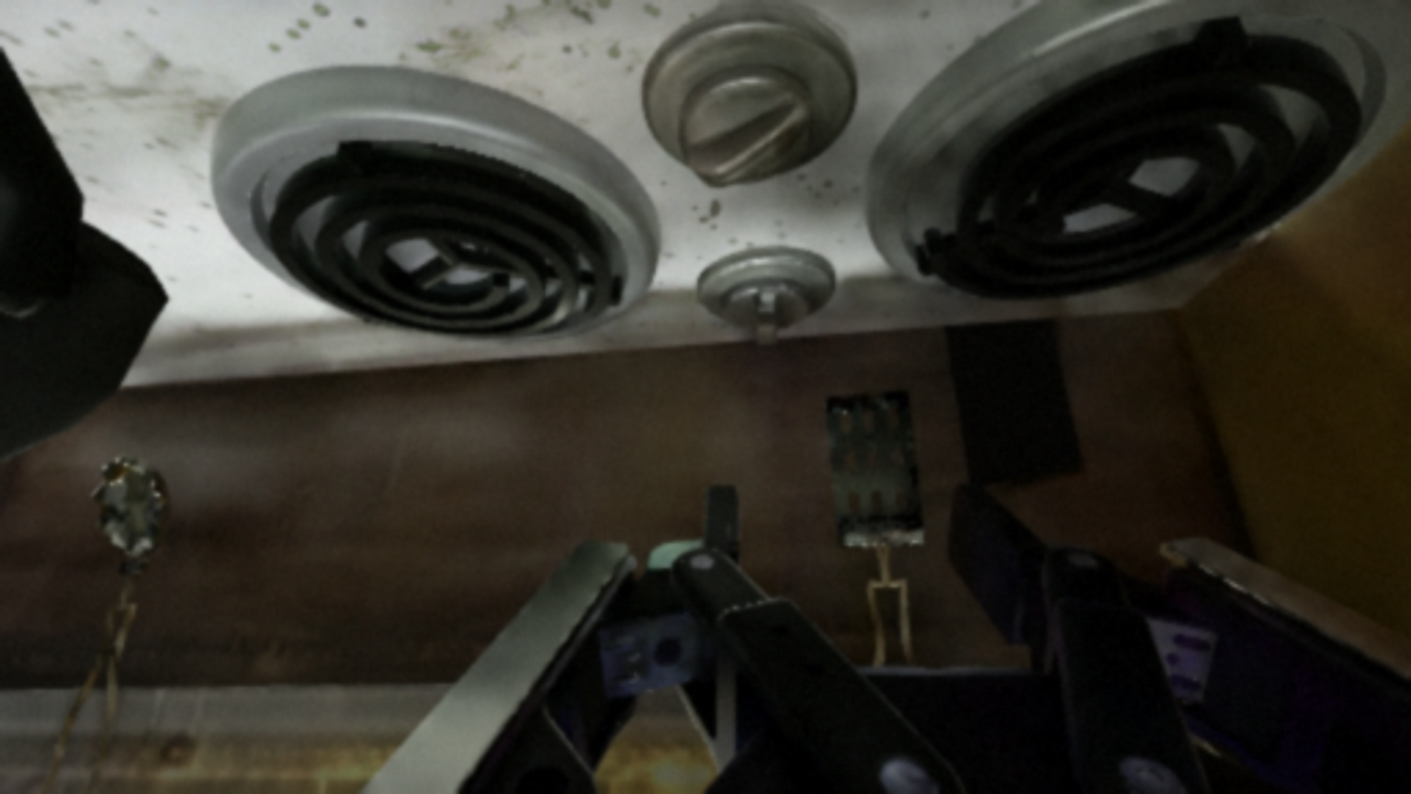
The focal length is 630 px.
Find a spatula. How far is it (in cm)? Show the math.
Pixel: (861, 439)
Endpoints: (838, 535), (923, 525)
Size in pixels = sqrt((923 - 838)^2 + (535 - 525)^2) = 86 px
Physical size: about 2.7 cm
Distance from the camera = focal length * physical size / size in pixels = 630 * 2.7 / 86 = 19.8 cm
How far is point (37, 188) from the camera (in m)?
0.043
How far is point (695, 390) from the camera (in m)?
0.296
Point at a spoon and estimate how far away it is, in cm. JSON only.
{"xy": [136, 530], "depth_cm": 25.7}
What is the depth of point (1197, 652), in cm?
10.9
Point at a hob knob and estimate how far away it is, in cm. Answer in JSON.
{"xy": [781, 296], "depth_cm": 23.7}
